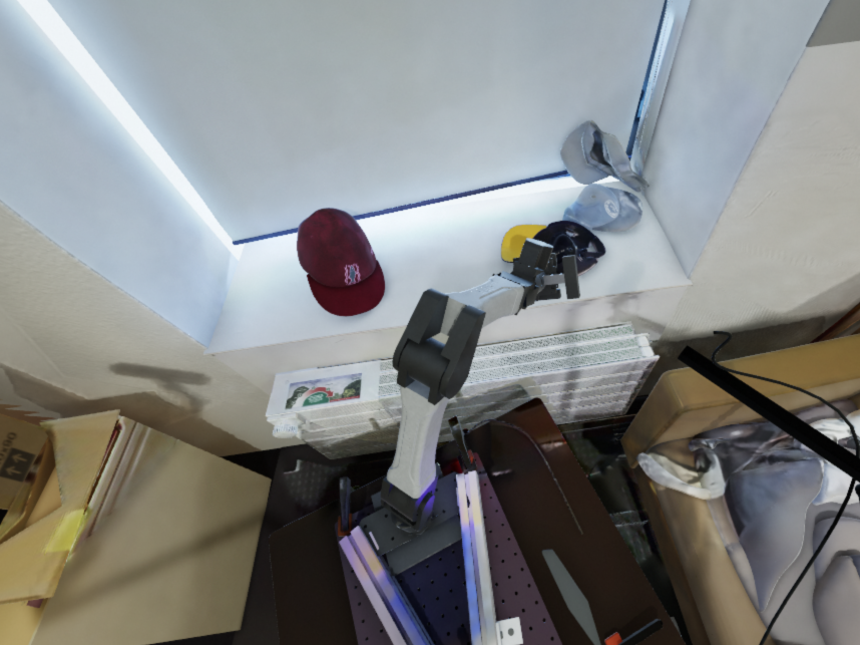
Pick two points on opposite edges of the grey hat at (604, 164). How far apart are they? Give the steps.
Physical span ≈ 16.7 cm
Edge pixels: (579, 183), (625, 150)
Span in the image = √((625 - 579)² + (183 - 150)²) = 57 px
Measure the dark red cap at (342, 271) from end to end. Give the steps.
Physical span ≈ 27.1 cm
Edge pixels: (314, 211), (361, 312)
Span in the image = √((361 - 314)² + (312 - 211)²) = 111 px
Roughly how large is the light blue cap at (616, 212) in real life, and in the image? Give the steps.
Physical span ≈ 19.8 cm
Edge pixels: (574, 201), (640, 218)
Span in the image = √((640 - 574)² + (218 - 201)²) = 68 px
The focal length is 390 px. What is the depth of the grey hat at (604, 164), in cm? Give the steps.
Distance = focal length · physical span / span in the image = 390 · 16.7 / 57 = 114.3 cm
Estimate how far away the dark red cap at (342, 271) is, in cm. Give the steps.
Distance = focal length · physical span / span in the image = 390 · 27.1 / 111 = 95.2 cm
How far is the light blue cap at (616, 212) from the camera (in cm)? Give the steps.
Distance = focal length · physical span / span in the image = 390 · 19.8 / 68 = 113.6 cm
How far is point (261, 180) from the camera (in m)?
1.01
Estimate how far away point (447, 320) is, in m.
0.56
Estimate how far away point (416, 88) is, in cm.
92.2
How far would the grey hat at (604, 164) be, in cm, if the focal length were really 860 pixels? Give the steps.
Distance = focal length · physical span / span in the image = 860 · 16.7 / 57 = 252.0 cm
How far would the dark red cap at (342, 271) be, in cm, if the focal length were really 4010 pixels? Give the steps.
Distance = focal length · physical span / span in the image = 4010 · 27.1 / 111 = 979.0 cm
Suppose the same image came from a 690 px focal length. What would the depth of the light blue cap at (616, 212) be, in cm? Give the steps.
Distance = focal length · physical span / span in the image = 690 · 19.8 / 68 = 200.9 cm
